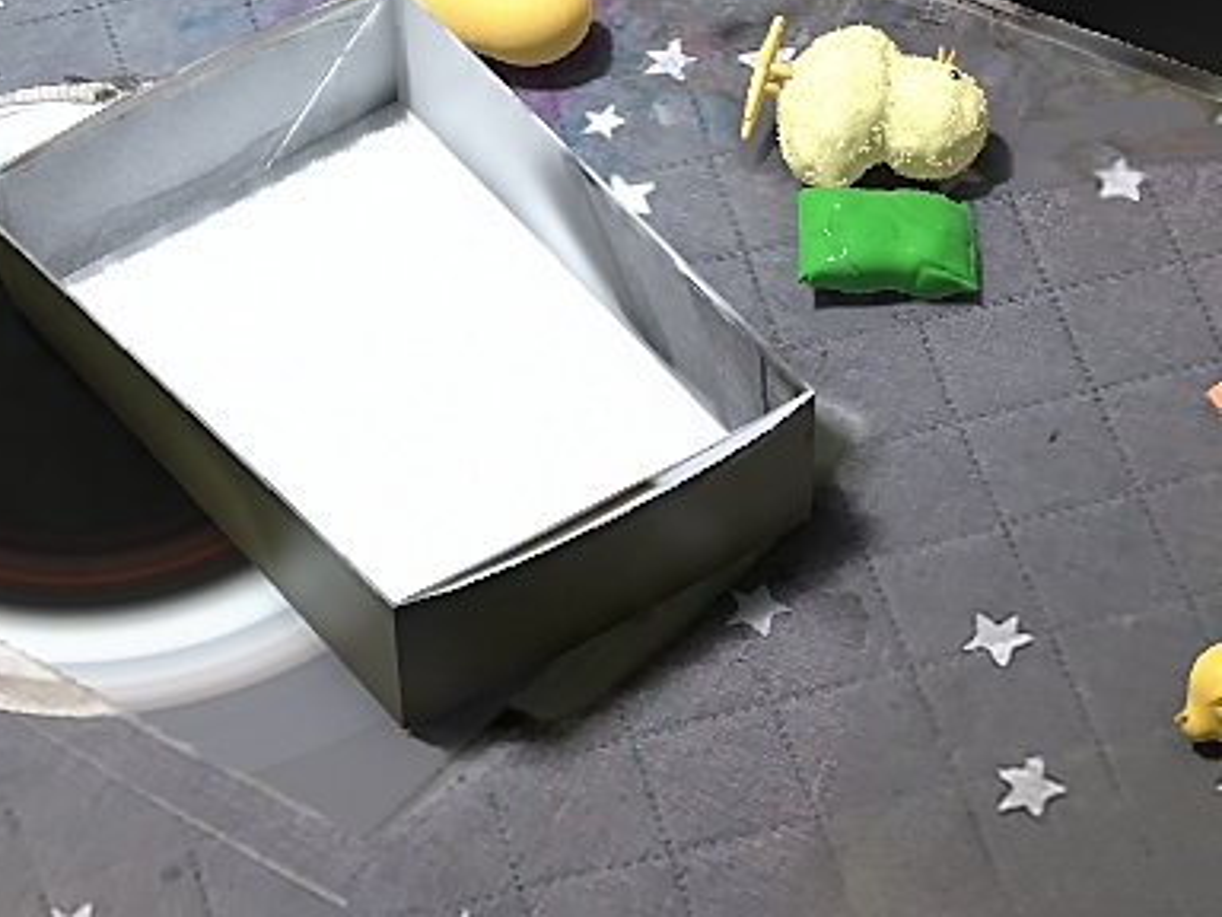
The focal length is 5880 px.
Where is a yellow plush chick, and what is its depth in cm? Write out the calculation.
Location: (870, 84)
Edge pixels: (748, 96), (986, 122)
Span in pixels = √((986 − 748)² + (122 − 96)²) = 239 px
Physical span ≈ 9.2 cm
Depth = focal length × physical span ÷ span in pixels = 5880 × 9.2 ÷ 239 = 226.3 cm
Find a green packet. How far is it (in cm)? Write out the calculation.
Location: (854, 230)
Edge pixels: (799, 238), (973, 245)
Span in pixels = √((973 − 799)² + (245 − 238)²) = 174 px
Physical span ≈ 6.6 cm
Depth = focal length × physical span ÷ span in pixels = 5880 × 6.6 ÷ 174 = 223.0 cm
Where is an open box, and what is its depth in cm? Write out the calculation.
Location: (351, 396)
Edge pixels: (208, 515), (588, 169)
Span in pixels = √((588 − 208)² + (515 − 169)²) = 514 px
Physical span ≈ 19.7 cm
Depth = focal length × physical span ÷ span in pixels = 5880 × 19.7 ÷ 514 = 225.4 cm
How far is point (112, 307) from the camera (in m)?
2.245
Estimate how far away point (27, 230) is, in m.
2.232
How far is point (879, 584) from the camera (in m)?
2.135
